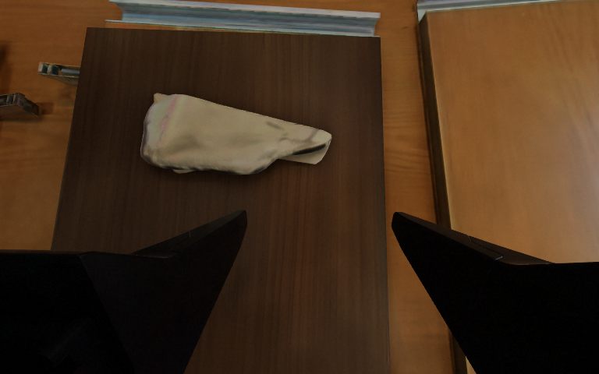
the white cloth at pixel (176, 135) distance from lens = 18.4 centimetres
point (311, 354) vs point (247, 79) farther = point (247, 79)
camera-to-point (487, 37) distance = 22.7 centimetres
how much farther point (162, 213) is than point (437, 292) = 12.9 centimetres
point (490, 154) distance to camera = 21.1 centimetres
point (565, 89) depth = 21.4 centimetres
